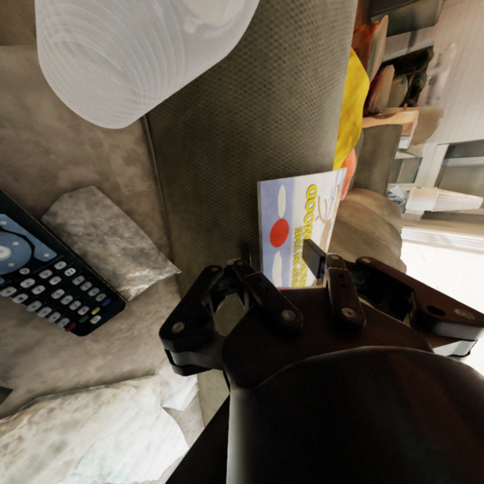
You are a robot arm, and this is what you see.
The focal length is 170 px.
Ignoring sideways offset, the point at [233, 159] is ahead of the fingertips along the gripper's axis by 6 millimetres.
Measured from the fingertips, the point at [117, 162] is 182 millimetres away.
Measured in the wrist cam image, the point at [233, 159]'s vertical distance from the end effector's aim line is 82 millimetres up.
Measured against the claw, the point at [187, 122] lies left.
